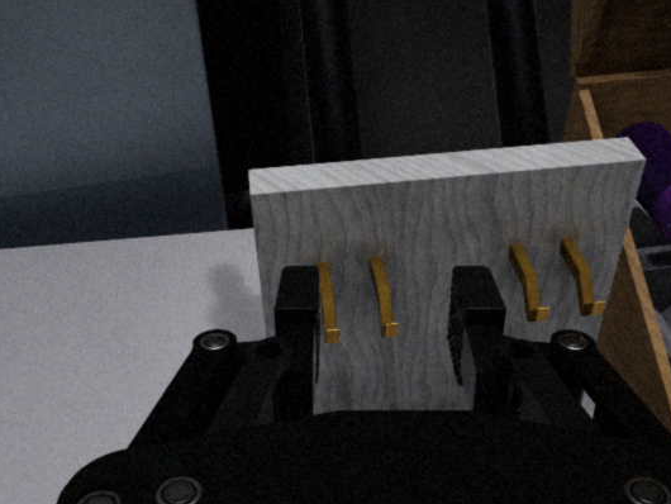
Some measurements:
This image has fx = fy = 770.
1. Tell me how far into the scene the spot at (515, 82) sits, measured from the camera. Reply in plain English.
Relative to the camera, the spot at (515, 82) sits at a depth of 0.260m.
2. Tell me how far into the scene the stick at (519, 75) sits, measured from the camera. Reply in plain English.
Relative to the camera, the stick at (519, 75) sits at a depth of 0.260m.
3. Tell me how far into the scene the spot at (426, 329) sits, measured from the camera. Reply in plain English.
Relative to the camera, the spot at (426, 329) sits at a depth of 0.279m.
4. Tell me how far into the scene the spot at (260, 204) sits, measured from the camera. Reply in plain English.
Relative to the camera, the spot at (260, 204) sits at a depth of 0.236m.
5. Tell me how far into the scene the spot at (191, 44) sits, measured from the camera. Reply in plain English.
Relative to the camera, the spot at (191, 44) sits at a depth of 0.529m.
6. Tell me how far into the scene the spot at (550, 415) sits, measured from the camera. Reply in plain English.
Relative to the camera, the spot at (550, 415) sits at a depth of 0.115m.
